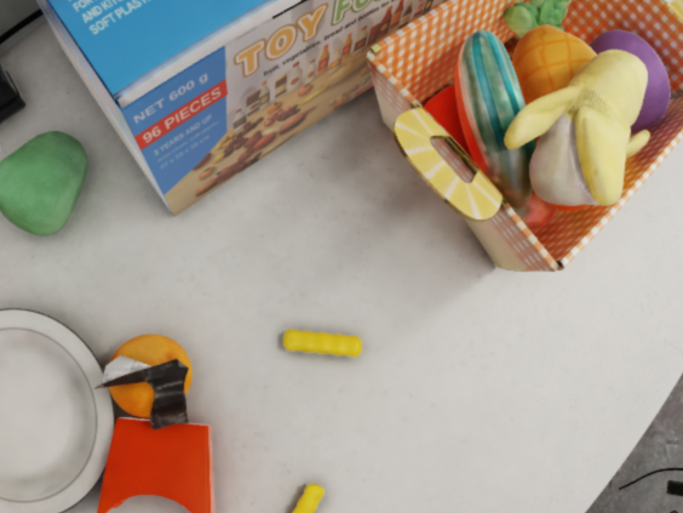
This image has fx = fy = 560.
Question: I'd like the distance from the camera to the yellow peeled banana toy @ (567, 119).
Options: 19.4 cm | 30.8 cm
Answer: 30.8 cm

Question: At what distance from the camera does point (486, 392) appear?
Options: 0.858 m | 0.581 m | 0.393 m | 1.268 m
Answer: 0.393 m

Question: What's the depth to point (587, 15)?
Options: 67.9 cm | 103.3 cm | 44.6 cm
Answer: 44.6 cm

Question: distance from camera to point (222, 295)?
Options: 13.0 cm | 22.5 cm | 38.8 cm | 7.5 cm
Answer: 38.8 cm

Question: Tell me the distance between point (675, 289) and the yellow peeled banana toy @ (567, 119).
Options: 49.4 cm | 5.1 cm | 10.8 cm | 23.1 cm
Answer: 23.1 cm

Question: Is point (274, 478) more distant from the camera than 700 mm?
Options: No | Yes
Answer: No

